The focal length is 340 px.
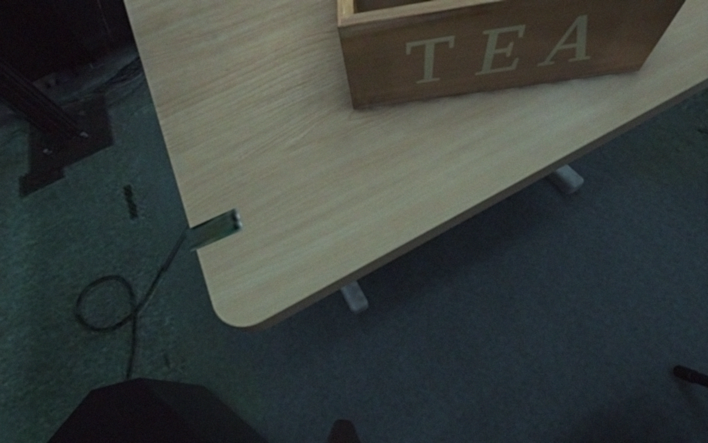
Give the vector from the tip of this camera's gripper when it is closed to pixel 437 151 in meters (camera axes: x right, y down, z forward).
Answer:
(0.067, -0.114, 0.165)

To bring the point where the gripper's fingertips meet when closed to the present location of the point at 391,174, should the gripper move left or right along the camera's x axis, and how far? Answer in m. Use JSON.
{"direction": "right", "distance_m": 0.031}

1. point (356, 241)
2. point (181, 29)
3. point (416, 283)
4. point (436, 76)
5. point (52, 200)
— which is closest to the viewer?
point (356, 241)

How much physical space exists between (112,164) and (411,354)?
1163mm

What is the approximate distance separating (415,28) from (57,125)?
57.89 inches

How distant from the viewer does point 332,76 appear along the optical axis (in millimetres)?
321

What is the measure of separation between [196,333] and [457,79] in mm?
847

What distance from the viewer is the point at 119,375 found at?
83.3cm

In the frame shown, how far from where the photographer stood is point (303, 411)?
73.7 centimetres

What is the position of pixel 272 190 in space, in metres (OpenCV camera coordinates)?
(-0.063, -0.024, 0.267)

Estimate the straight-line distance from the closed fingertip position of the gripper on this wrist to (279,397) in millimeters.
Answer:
756

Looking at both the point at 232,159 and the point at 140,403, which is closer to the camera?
the point at 232,159

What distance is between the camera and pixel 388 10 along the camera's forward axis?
23.2 centimetres

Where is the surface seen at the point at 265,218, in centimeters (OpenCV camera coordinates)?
(-6.6, -0.2, 25.5)

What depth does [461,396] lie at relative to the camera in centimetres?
70.9

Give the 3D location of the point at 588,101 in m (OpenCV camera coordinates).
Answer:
(0.180, -0.092, 0.263)

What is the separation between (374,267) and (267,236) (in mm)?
80

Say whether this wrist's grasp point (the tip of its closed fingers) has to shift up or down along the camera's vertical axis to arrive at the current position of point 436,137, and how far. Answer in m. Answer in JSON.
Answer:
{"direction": "up", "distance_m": 0.126}

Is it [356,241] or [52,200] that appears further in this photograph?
[52,200]

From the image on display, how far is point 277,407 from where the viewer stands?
74.8 cm

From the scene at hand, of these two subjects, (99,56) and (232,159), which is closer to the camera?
(232,159)

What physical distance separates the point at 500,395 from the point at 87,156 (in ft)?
4.83

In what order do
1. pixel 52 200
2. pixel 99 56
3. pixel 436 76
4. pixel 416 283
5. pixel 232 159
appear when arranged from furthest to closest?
pixel 99 56, pixel 52 200, pixel 416 283, pixel 232 159, pixel 436 76

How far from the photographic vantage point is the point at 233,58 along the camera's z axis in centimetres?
35.8

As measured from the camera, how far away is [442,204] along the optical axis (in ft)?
0.78

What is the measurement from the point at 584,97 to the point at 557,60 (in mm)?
36

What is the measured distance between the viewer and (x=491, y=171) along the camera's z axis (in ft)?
0.81
